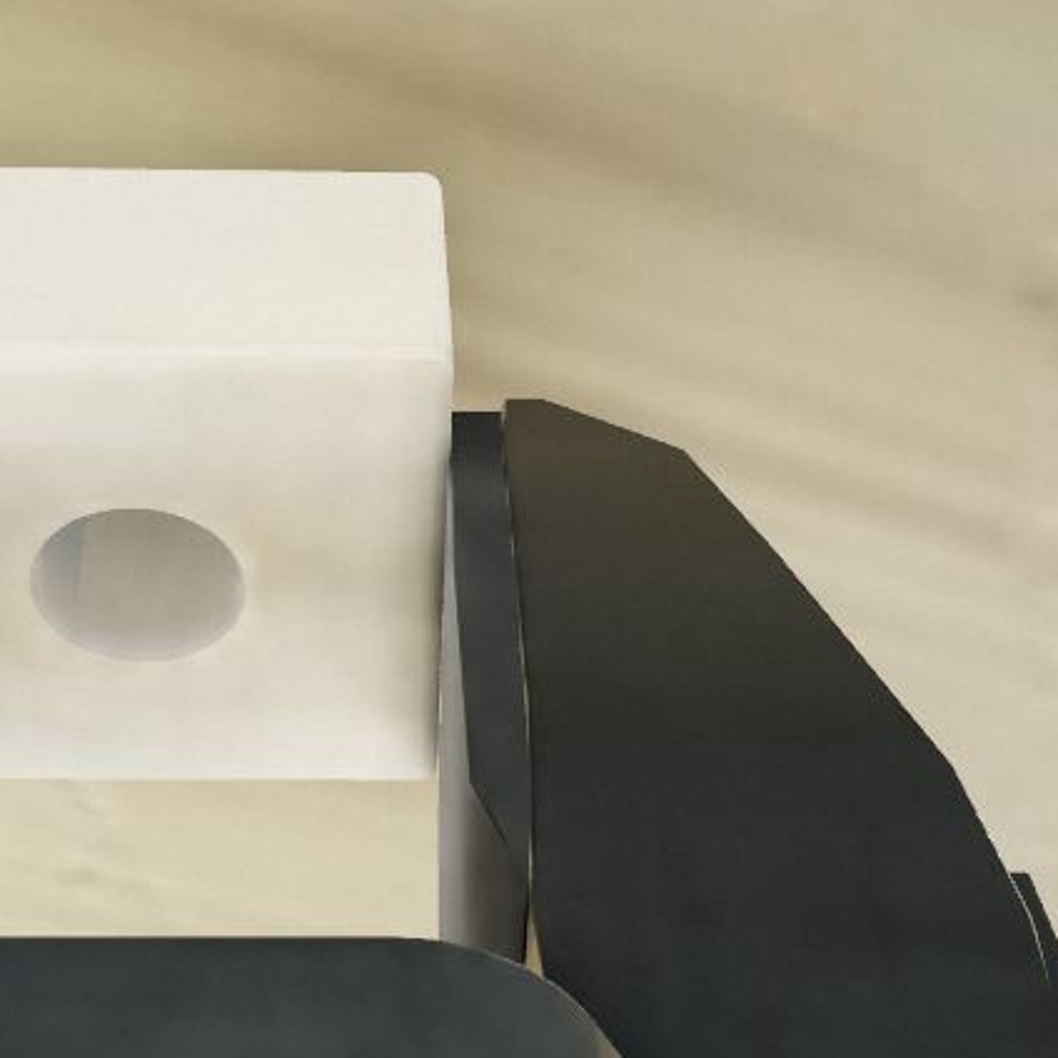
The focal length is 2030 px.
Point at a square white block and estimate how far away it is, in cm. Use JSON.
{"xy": [76, 487], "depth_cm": 9.3}
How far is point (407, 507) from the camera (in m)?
0.094
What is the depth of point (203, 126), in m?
0.125
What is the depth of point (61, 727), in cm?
10.4
